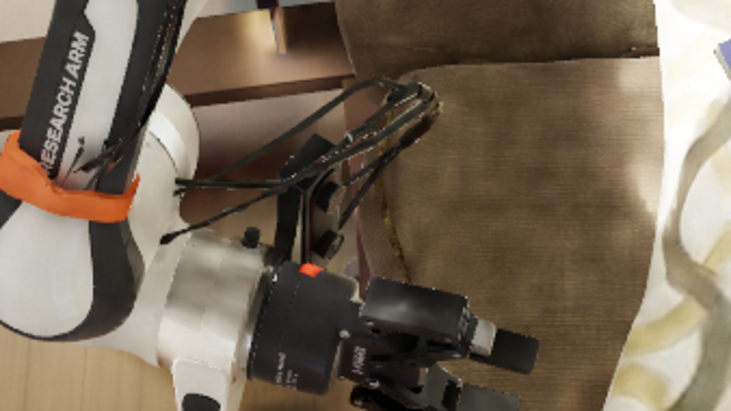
Find the depth of point (394, 197).
Somewhere near 1.40m.
Depth estimate for point (528, 20), please.
Somewhere near 1.48m.
Point (690, 262) is it farther from camera than point (362, 46)? True or false?
False
Range to point (680, 48)?
That's 1.22m.
